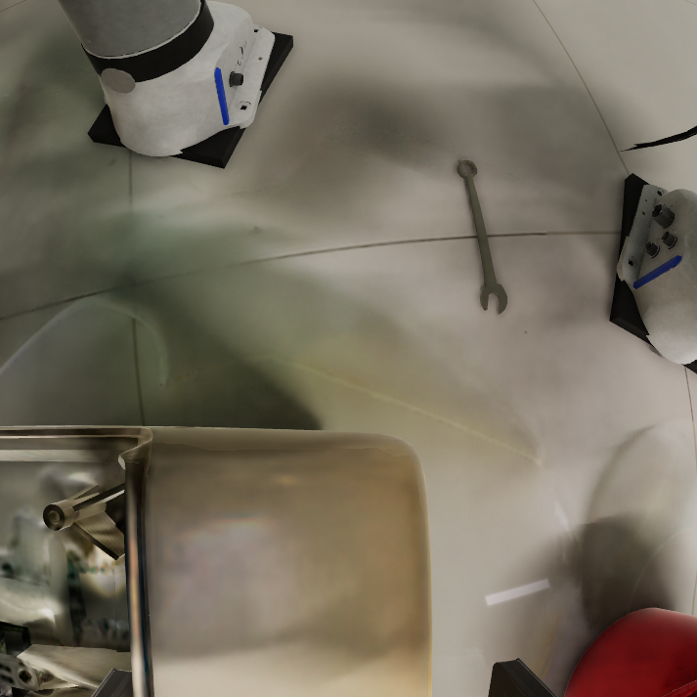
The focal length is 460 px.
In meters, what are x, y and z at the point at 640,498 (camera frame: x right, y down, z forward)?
(0.331, 0.153, 0.425)

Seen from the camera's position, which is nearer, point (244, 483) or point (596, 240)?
point (244, 483)

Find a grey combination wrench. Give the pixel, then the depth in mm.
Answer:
(489, 283), 440 mm

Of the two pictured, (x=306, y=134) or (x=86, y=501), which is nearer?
(x=86, y=501)

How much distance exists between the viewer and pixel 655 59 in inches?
22.35

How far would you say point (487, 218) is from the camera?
1.513ft

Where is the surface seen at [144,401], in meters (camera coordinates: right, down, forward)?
(-0.188, 0.046, 0.394)

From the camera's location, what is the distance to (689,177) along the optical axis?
518 millimetres

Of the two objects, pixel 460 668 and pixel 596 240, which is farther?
pixel 596 240

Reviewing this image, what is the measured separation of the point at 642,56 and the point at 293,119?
617mm

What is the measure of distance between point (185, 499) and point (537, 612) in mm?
449

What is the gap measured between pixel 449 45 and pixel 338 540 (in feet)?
2.037

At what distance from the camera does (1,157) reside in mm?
428

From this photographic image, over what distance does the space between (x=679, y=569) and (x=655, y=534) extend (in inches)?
2.91

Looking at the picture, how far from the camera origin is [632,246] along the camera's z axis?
453 mm

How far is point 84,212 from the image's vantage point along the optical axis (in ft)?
1.388

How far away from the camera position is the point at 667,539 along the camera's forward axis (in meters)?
0.420

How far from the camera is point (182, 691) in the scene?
0.072 meters
